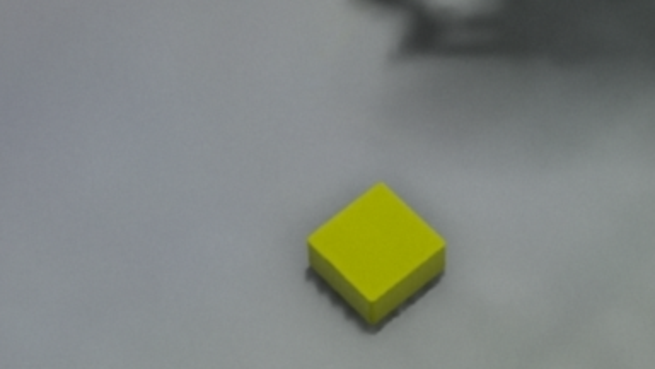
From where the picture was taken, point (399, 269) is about 694 millimetres away.
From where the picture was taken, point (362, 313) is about 700 millimetres away.
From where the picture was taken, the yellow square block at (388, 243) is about 699 millimetres away.
